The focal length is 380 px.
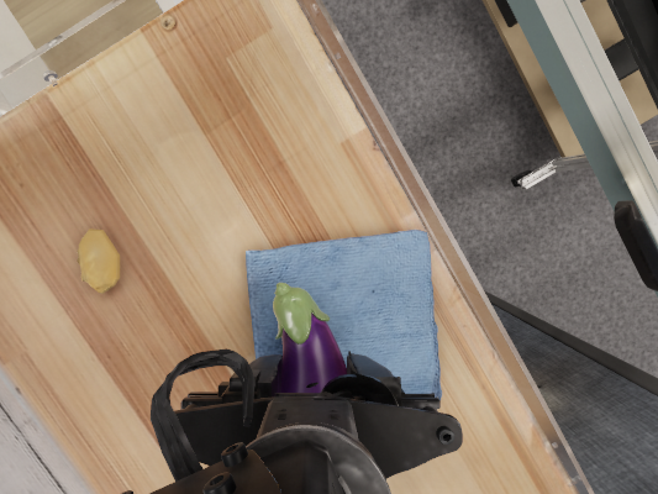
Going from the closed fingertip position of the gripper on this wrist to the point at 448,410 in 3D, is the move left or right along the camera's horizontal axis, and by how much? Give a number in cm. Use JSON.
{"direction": "right", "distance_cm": 8.0}

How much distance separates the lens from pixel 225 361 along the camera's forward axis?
0.357ft

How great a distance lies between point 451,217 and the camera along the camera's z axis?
2.714 ft

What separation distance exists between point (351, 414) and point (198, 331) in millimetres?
131

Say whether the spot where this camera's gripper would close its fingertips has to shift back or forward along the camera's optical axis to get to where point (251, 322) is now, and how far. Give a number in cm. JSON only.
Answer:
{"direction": "forward", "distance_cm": 2.6}

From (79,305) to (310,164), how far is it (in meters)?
0.154

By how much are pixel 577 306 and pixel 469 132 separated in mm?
452

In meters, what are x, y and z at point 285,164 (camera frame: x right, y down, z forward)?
(-0.024, -0.045, 0.211)

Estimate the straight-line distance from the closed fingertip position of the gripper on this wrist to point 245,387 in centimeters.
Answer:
9.5

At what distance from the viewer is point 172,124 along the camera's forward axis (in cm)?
20.6

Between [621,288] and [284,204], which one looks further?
[621,288]

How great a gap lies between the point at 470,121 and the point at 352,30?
305mm

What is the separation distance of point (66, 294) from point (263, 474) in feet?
0.673

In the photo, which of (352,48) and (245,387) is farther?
(352,48)

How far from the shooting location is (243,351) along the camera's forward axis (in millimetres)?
222

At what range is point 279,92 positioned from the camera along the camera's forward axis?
207 mm

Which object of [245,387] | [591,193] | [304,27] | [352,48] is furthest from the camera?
[591,193]

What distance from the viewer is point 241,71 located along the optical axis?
20.4 cm

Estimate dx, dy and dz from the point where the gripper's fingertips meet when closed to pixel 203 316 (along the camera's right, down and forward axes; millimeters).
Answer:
(-64, -26, 24)

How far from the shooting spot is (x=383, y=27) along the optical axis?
2.547 ft

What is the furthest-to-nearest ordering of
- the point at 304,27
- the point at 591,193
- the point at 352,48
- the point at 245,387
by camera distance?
the point at 591,193 > the point at 352,48 > the point at 304,27 > the point at 245,387

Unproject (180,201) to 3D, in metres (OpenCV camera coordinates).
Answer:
(-0.082, -0.025, 0.211)

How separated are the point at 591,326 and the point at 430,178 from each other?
493mm

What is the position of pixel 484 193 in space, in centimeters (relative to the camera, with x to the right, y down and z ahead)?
(32.9, -11.4, 82.5)

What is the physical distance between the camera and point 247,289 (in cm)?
21.8

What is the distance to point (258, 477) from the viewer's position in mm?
63

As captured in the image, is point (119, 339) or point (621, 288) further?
point (621, 288)
